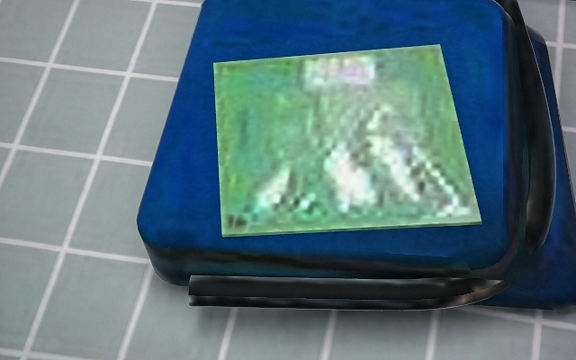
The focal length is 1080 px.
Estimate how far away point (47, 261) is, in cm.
44.1
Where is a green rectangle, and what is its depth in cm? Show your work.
Location: (314, 129)
Edge pixels: (217, 146), (461, 134)
Size in pixels = √((461 − 217)² + (146 − 134)²) = 244 px
Physical size ≈ 9.3 cm
Depth = focal length × physical size ÷ size in pixels = 1080 × 9.3 ÷ 244 = 41.2 cm
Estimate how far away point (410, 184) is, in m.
0.399
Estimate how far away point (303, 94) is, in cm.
42.6
